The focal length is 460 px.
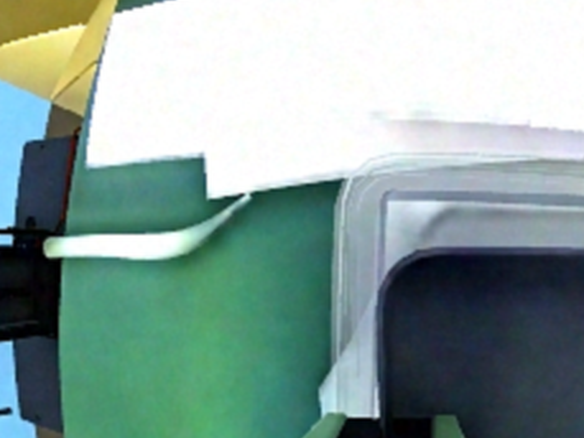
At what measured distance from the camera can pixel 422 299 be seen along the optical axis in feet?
0.271

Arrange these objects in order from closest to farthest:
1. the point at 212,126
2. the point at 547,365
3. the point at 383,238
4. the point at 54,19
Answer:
the point at 547,365, the point at 383,238, the point at 212,126, the point at 54,19

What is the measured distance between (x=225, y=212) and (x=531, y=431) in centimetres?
14.1

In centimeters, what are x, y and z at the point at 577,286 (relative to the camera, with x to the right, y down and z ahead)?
(5.3, 1.2, 7.4)

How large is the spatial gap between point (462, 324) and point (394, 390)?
0.74 inches

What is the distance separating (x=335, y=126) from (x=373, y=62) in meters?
0.029

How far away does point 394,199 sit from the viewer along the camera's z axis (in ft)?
0.437

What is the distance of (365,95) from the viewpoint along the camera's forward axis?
17.1 centimetres

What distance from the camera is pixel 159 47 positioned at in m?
0.210

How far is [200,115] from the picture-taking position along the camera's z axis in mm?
198

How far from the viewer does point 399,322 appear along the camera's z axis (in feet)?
0.274

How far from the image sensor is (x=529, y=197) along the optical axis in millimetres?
122

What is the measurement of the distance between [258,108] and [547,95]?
0.375 ft

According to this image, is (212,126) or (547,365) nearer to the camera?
(547,365)

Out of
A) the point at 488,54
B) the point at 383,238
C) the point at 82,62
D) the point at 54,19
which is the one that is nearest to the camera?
the point at 383,238

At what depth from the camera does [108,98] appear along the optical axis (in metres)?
0.215

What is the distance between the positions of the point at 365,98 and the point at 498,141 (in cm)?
5.3

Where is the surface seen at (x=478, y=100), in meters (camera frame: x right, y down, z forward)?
(0.068, -0.047, 0.160)

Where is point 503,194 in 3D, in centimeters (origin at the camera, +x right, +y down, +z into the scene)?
(6.1, -0.8, 12.4)

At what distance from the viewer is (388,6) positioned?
173 millimetres

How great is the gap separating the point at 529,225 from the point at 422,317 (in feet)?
0.183

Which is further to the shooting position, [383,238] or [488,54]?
[488,54]
